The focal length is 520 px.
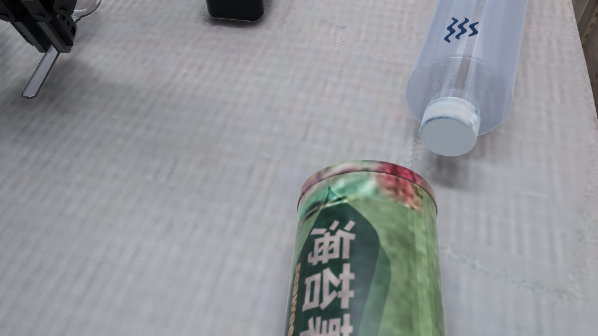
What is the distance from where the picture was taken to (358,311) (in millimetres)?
191

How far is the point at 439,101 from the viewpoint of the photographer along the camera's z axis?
0.973ft

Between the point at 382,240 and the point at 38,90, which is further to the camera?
the point at 38,90

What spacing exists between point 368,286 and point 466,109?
0.452 ft

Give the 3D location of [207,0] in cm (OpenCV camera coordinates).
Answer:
(-7.4, -13.4, 41.9)

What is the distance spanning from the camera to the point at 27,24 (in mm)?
353

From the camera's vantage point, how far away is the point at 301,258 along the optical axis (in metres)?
0.22

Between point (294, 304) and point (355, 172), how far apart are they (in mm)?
64

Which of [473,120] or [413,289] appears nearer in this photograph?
[413,289]

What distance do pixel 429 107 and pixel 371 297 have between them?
144 millimetres

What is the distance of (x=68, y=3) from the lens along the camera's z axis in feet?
1.07

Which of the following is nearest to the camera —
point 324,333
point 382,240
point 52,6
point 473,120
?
point 324,333

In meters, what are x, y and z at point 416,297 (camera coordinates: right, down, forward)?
(0.045, 0.050, 0.199)

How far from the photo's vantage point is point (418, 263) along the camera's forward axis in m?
0.21

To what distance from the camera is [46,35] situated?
1.185 ft

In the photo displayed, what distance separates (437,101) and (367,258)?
0.13m

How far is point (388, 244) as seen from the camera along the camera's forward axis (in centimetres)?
21.0
